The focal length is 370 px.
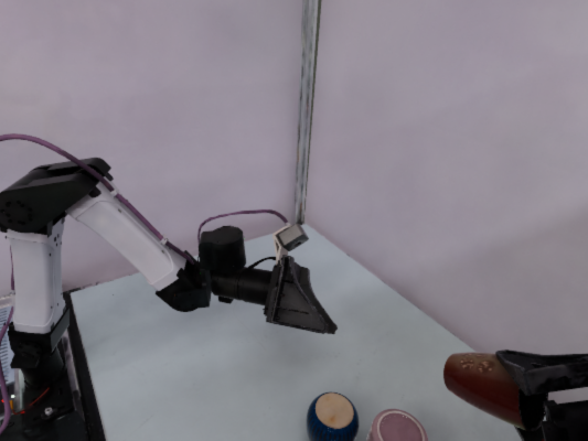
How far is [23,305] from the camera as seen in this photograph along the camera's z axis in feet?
1.888

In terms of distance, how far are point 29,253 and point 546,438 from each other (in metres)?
0.642

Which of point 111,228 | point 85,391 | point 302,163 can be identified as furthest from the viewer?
point 302,163

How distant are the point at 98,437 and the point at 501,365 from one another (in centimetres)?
63.3

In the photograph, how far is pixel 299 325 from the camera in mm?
530

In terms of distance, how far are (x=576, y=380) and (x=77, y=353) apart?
83.6cm

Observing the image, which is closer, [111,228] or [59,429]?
[111,228]

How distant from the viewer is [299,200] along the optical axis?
1.245 metres

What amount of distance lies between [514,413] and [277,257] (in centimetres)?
35.4

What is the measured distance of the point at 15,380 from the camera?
0.683 meters

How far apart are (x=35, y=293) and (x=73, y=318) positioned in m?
0.323

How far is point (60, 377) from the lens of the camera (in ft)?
2.221

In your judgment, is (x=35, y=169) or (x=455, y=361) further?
(x=35, y=169)

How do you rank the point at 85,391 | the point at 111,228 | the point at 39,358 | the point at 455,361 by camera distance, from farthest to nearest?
the point at 85,391 → the point at 39,358 → the point at 111,228 → the point at 455,361

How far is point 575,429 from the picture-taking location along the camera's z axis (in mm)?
287

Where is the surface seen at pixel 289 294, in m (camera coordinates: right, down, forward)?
(-0.006, 0.110, 0.545)

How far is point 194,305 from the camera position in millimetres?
595

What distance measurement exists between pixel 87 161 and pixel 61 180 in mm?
68

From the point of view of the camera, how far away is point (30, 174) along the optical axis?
1.690ft

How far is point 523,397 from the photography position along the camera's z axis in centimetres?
39.6

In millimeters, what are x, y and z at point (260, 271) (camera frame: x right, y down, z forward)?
(-54, 84, 601)

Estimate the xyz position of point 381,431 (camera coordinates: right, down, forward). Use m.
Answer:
(0.131, 0.318, 0.553)

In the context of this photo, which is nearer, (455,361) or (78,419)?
(455,361)
